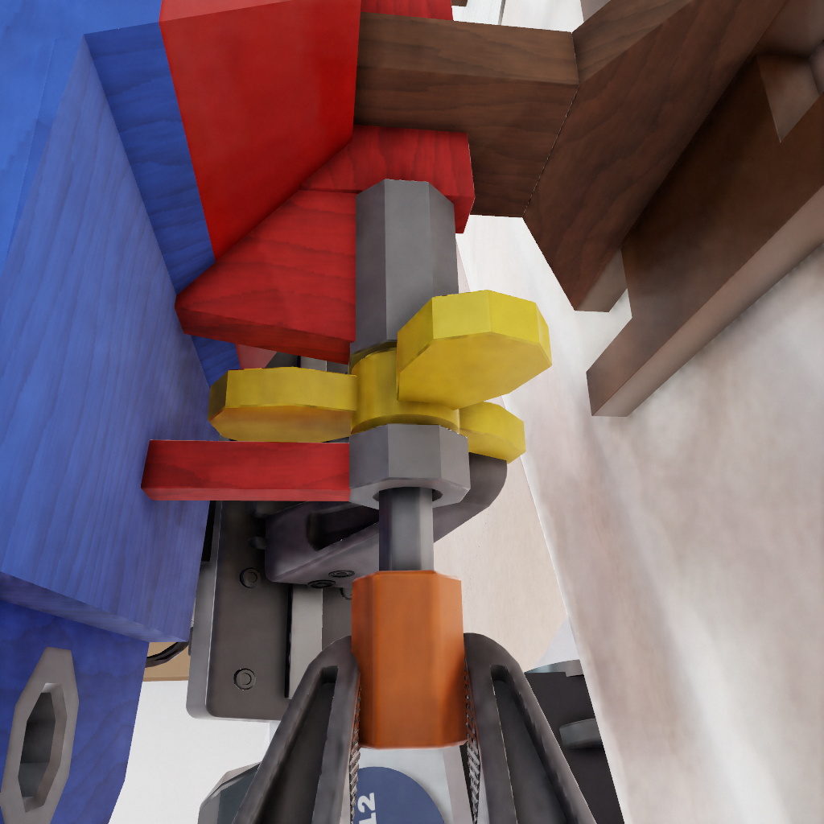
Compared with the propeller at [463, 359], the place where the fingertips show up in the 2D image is lower.
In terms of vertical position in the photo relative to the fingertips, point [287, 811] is further down.
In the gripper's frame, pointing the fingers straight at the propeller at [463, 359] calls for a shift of 0.7 centimetres right and 4.9 centimetres up.
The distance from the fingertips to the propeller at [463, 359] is 5.0 centimetres.
